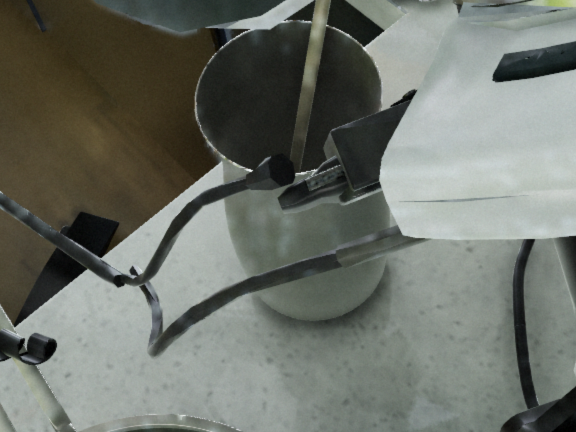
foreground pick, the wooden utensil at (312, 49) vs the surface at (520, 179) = The surface at (520, 179)
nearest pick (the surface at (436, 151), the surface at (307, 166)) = The surface at (436, 151)
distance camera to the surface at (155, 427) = 0.41 metres
